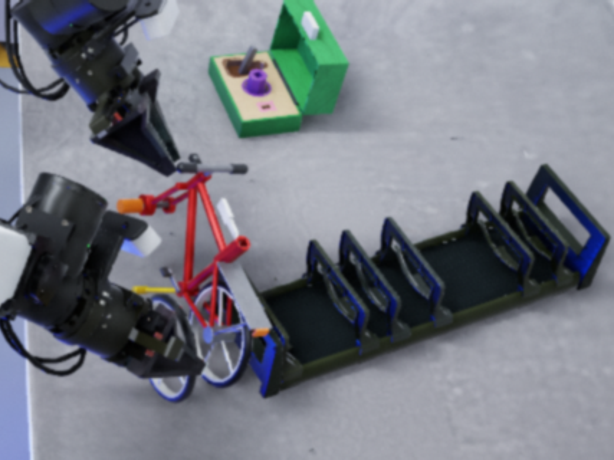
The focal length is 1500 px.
### The bike located at (x=246, y=314) from the orange cylinder located at (x=138, y=206), distance? [m] Tell me briefly.
Straight line: 0.18 m.

### Which of the two, the bike located at (x=246, y=314) or the case located at (x=298, y=48), is further from the camera? Tell me briefly.
The case.

### Is the point at (x=22, y=17) nearer to the point the photo was taken from than the point at (x=403, y=74)?
yes

### Checking: how far is the orange cylinder located at (x=138, y=206) from my camera right now? [m] Tell me briefly.
1.45 m from the camera.

### Quick one: the point at (x=373, y=43) or the point at (x=516, y=355), which is farther out from the camera? Tell me briefly.
Probably the point at (x=373, y=43).

